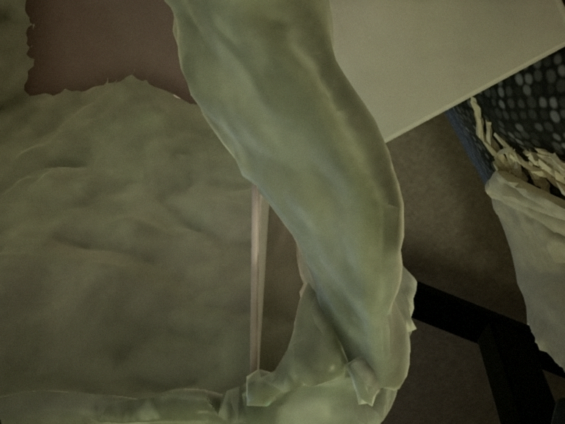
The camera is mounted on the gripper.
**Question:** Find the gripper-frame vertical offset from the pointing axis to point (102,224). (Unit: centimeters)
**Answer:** down: 4.7 cm

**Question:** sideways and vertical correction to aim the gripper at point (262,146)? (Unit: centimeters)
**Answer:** left: 0.3 cm and up: 3.3 cm

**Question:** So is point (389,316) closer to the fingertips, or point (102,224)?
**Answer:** point (389,316)

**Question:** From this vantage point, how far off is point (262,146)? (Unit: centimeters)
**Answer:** 13.2 cm

